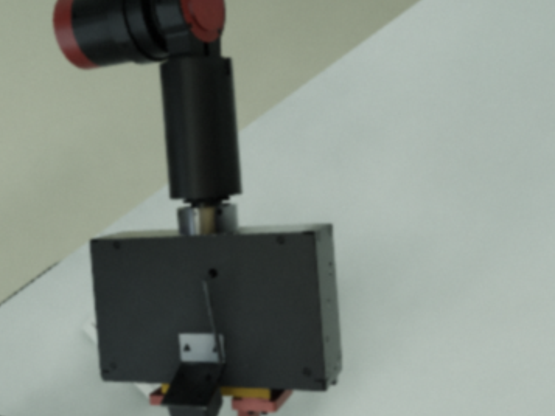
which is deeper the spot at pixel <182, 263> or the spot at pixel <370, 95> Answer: The spot at pixel <370, 95>.
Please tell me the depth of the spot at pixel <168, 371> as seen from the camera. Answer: 44.1 cm.
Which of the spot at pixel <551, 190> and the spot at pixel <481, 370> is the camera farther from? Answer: The spot at pixel <551, 190>.
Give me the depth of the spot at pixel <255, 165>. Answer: 71.3 cm.
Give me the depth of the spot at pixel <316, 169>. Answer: 68.7 cm.
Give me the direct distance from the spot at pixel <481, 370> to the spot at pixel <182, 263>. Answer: 22.1 cm.
